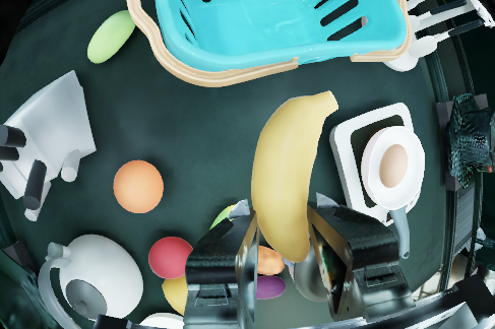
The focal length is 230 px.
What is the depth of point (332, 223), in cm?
9.4
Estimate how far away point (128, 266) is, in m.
0.234
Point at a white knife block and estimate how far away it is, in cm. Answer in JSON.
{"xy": [53, 130], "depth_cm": 13.9}
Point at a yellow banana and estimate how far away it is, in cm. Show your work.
Position in the image: (283, 169)
Edge pixels: (273, 247), (303, 96)
Size in the image = √((303 - 273)² + (247 - 96)²) = 154 px
True size ≈ 8.2 cm
Depth = focal length · true size / size in the image = 230 · 8.2 / 154 = 12.2 cm
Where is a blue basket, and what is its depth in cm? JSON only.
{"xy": [263, 46], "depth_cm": 26.3}
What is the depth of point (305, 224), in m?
0.124
